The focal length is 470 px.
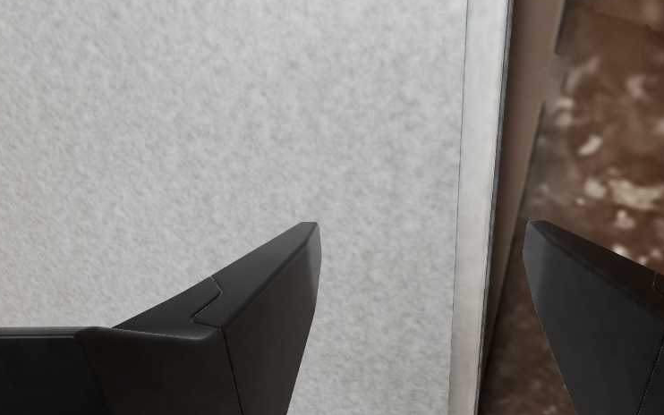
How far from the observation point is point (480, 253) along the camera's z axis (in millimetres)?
139

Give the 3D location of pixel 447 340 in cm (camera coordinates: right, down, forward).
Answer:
(4.1, 4.7, 15.6)

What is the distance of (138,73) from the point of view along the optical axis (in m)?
0.170

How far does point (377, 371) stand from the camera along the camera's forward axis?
0.178 meters

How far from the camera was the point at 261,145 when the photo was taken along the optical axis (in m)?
0.158

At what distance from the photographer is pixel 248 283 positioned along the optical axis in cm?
7.7

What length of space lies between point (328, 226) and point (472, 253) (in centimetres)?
4.9

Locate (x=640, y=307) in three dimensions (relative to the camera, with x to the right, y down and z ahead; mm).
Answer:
(45, 14, 61)

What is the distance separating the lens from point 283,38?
0.456 ft

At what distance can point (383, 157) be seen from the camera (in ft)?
0.457

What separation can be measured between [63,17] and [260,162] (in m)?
0.081

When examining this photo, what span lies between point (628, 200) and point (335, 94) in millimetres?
92

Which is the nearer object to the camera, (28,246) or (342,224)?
(342,224)

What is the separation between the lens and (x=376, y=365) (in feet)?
0.580

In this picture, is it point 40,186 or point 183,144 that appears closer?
point 183,144

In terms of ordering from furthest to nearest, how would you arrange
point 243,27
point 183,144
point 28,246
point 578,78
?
point 28,246 → point 183,144 → point 243,27 → point 578,78

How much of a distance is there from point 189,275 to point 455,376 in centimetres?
11.5

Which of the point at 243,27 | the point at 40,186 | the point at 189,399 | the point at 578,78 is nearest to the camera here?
the point at 189,399

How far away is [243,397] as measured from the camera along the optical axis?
0.230 ft

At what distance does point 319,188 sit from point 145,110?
6.8 cm

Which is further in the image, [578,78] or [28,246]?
[28,246]

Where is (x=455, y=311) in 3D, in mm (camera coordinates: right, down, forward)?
(43, 36, 152)

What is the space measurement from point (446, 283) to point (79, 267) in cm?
17.7
